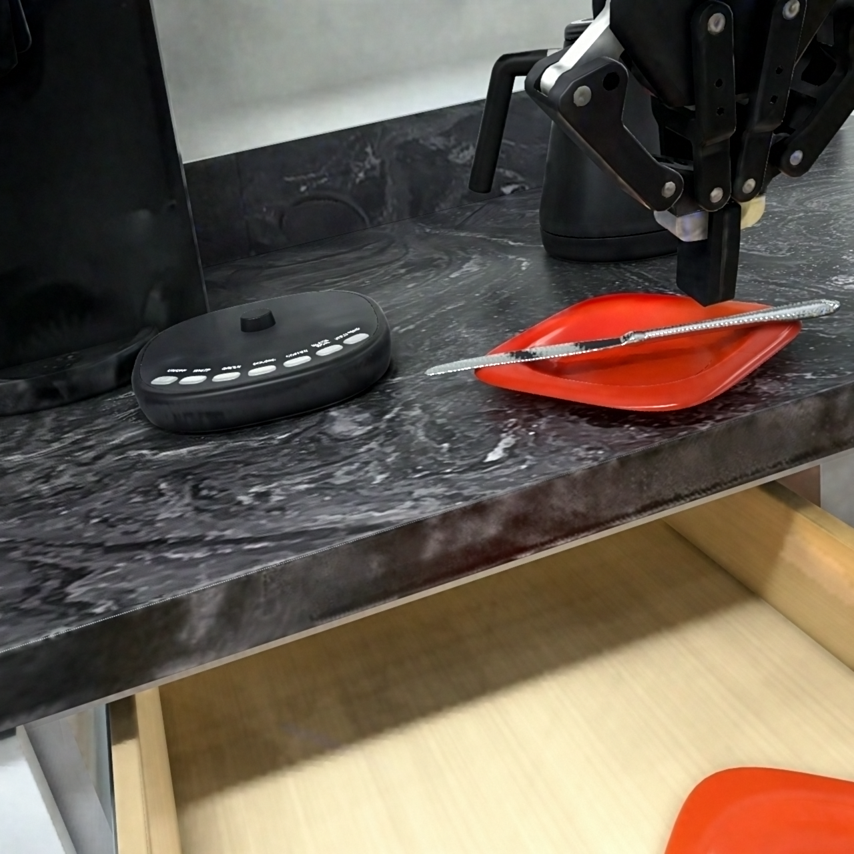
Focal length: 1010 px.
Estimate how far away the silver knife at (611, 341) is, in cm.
54.7
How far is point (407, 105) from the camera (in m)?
1.006
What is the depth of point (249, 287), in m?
0.882
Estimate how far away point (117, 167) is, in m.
0.684
